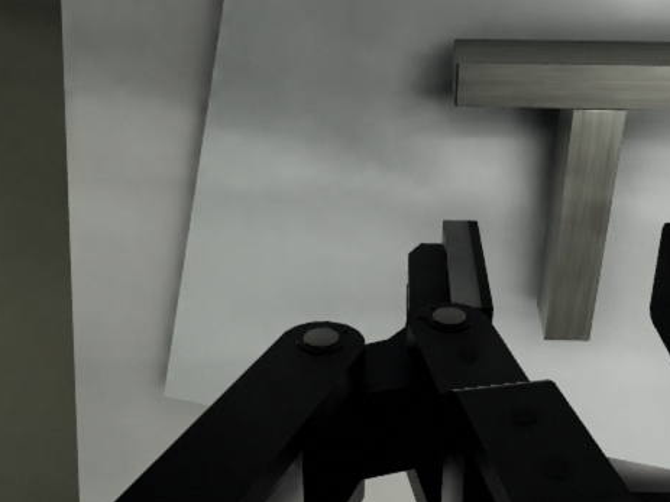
As seen in the photo, which lies farther from the camera: the spot at column 36, row 146 or the spot at column 311, row 220?
(A) the spot at column 36, row 146
(B) the spot at column 311, row 220
A
What's the distance to the spot at column 437, row 201 from the camera position?
(A) 0.205 m
(B) 0.065 m
(C) 0.116 m
A
depth from camera for the spot at column 382, row 365
(A) 0.123 m
(B) 0.179 m
(C) 0.261 m
(D) 0.379 m
A
